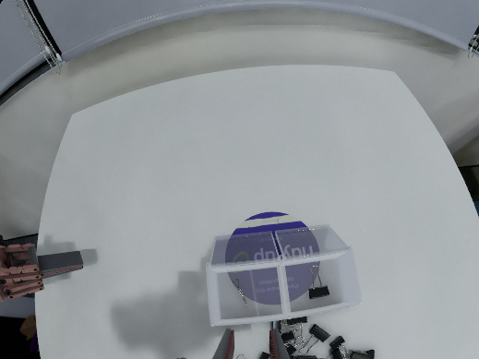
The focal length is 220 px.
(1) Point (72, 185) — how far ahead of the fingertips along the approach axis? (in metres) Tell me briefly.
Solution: Looking down the gripper's axis, the fingertips are behind point (72, 185) by 0.155 m.
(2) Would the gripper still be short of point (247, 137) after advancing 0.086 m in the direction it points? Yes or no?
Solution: Yes
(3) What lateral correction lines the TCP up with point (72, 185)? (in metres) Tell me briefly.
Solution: To line the gripper up with point (72, 185), it needs to move 0.356 m left.
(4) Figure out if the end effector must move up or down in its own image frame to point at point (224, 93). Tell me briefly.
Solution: Per the wrist feed, pointing the jaws at point (224, 93) needs a move up.
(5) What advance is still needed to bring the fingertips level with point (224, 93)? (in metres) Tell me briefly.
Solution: The along-axis distance from the fingertips to point (224, 93) works out to 0.212 m.
